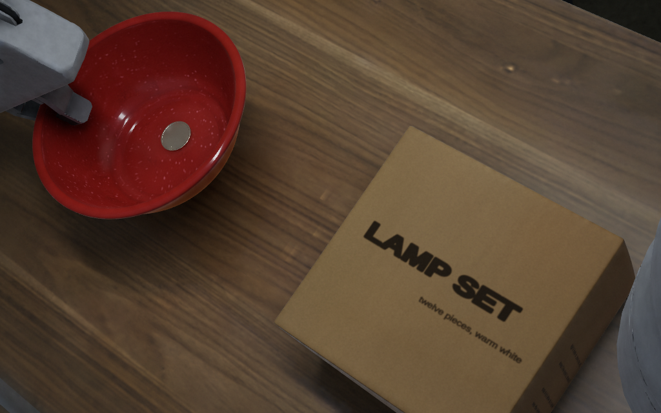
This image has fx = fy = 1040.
In this photo, does the silver coin at x=175, y=130 lie less than 1000 mm from the point the shot was taken from? Answer in JSON.
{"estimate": true}
Please report how much more distance separates the camera from the point at x=59, y=363 than from the point at x=559, y=270. In mm, please. Answer in JSON.
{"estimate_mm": 189}
Going by depth from the camera, is the cardboard box at x=439, y=257 the nearer one relative to the point at x=58, y=122? Answer in JSON.
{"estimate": true}
Which would the camera see as farther away: the point at x=256, y=310 or the point at x=317, y=263? Answer in JSON.
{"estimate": "point at x=256, y=310"}
How far into the scene is the point at x=603, y=202, counting from the camera in mm? Answer in JSON.
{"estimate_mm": 688}
What's the distance from my viewpoint to the point at x=373, y=135 in mm? Answer in JSON.
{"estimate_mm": 765}
